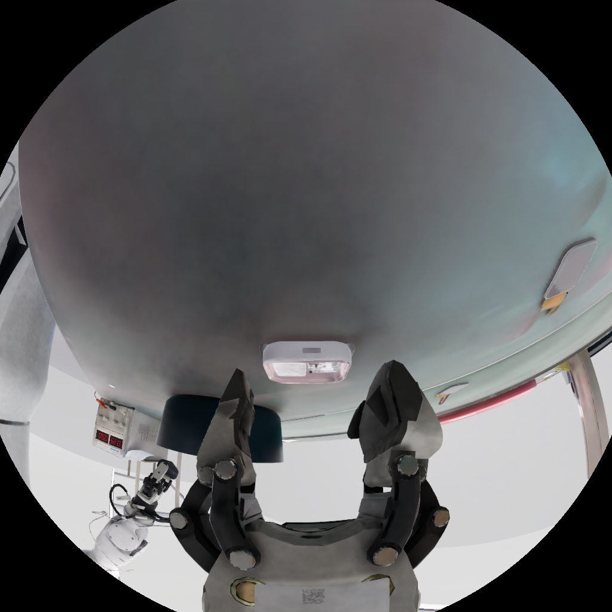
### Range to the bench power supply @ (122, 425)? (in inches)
16.6 inches

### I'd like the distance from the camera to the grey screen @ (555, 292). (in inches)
3.0 inches

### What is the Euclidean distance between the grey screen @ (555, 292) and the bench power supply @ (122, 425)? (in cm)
80.7 centimeters

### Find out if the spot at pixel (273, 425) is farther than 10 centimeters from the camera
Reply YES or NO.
YES

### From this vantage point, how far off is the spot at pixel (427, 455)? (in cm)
6.8 centimeters

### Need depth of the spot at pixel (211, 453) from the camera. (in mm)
72 millimeters

